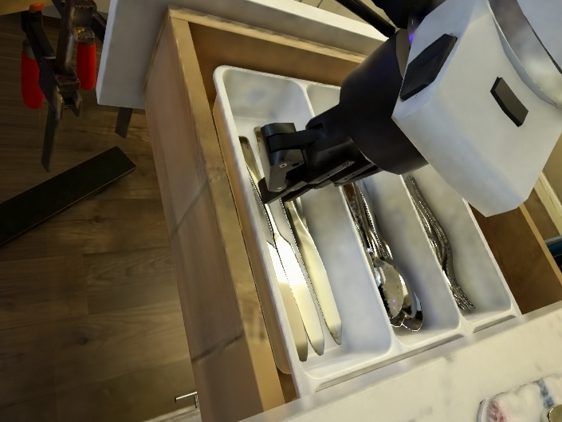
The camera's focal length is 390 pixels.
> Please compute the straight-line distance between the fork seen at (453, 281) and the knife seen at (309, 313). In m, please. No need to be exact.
0.20m
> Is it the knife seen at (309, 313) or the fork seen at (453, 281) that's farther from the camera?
The fork
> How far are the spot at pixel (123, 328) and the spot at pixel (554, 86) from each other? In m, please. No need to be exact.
0.99m
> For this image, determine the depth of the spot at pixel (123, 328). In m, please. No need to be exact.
0.95m
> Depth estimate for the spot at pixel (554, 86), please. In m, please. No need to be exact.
0.16m
